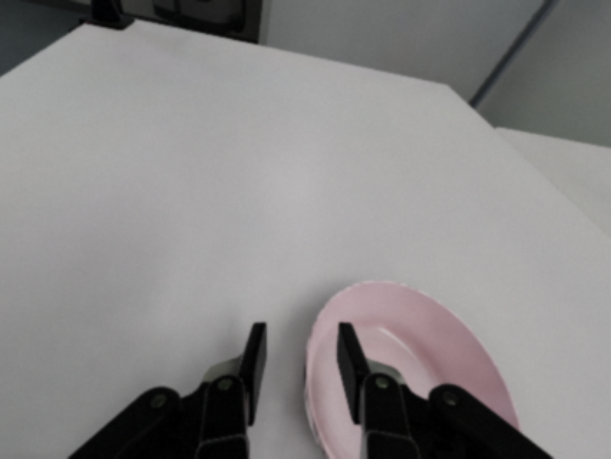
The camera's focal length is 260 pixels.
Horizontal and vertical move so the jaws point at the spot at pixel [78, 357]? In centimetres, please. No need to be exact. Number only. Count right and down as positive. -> -13, +2
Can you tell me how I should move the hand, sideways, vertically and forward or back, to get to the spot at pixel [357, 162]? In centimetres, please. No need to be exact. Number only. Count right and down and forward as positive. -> +8, -11, +24
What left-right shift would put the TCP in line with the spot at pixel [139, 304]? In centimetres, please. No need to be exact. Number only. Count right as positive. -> -11
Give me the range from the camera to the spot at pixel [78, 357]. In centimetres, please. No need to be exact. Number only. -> 15
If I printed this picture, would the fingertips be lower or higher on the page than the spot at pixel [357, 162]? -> lower
